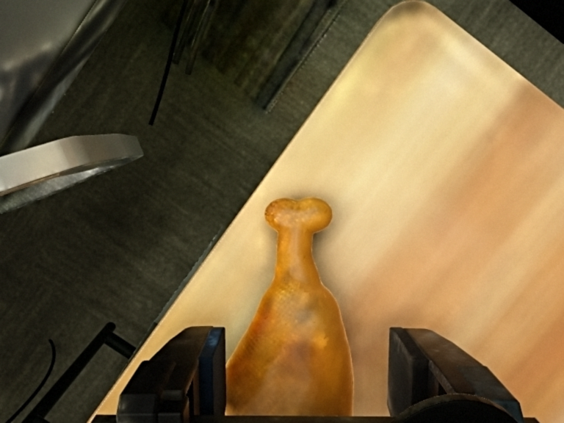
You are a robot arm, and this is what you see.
Measured from the camera, is the spot at (263,217) farther than the spot at (470,23)?
Options: Yes | No
No
Measured from the camera, is the spot at (284,393) farther than the spot at (74,275)?
Options: No | Yes
No
Measured from the camera, is the spot at (113,342) farther than the spot at (346,220)?
Options: Yes | No
Yes
